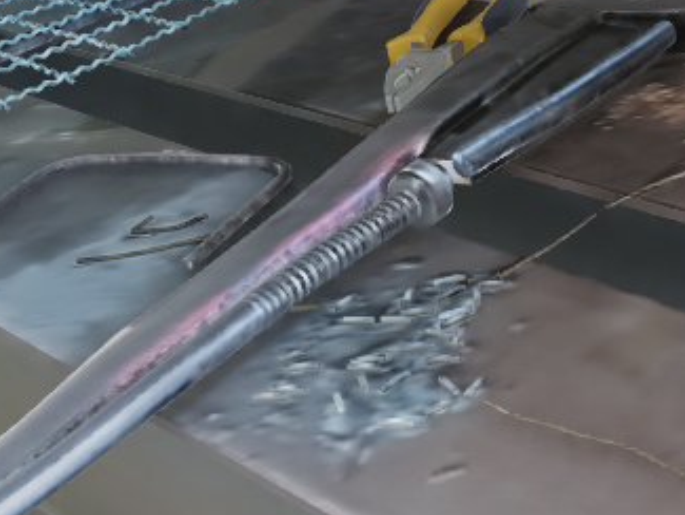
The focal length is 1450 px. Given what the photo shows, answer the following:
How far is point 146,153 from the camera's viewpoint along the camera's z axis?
2.441 ft

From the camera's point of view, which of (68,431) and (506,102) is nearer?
(68,431)

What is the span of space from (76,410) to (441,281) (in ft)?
0.49

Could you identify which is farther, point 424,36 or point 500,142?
point 424,36

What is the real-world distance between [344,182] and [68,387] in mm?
163

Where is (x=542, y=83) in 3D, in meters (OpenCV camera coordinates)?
(0.094, -0.081, 0.680)

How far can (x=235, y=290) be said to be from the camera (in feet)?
1.84

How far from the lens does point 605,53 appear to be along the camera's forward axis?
70.5 cm

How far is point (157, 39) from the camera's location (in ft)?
3.00

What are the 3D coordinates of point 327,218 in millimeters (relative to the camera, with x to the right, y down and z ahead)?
(-6, -16, 602)

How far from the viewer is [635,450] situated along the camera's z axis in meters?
0.44

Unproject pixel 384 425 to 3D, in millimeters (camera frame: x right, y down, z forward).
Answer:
(14, 57, 490)

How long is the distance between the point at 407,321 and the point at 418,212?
0.241ft

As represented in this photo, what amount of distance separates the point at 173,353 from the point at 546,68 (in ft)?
0.85

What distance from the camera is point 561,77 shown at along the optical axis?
68.5cm

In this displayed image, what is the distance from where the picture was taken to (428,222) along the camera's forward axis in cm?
61.0

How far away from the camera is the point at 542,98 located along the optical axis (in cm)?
67.1

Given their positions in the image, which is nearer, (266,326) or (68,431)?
(68,431)

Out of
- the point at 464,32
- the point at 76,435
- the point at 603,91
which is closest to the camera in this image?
the point at 76,435

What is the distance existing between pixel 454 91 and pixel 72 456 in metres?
0.28

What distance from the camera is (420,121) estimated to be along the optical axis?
25.81 inches

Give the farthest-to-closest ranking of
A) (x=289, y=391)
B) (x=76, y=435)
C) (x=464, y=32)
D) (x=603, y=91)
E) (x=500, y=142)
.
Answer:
(x=464, y=32)
(x=603, y=91)
(x=500, y=142)
(x=289, y=391)
(x=76, y=435)
